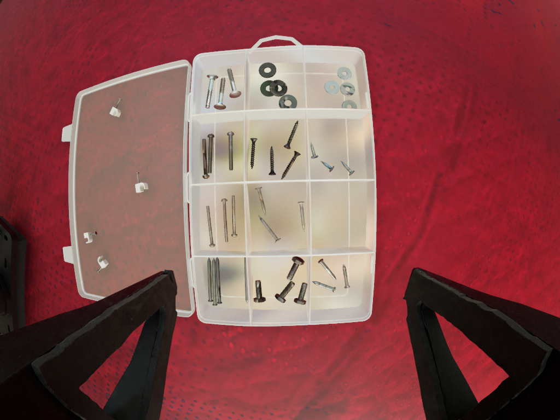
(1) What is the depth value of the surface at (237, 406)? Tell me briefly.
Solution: About 9.5 inches.
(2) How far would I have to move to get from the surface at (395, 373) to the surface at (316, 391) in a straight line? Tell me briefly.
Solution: Just about 3.5 inches.
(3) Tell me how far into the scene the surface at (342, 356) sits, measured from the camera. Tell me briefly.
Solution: 9.3 inches, roughly.
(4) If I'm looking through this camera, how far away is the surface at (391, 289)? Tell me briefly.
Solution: It's roughly 9.1 inches from the lens.
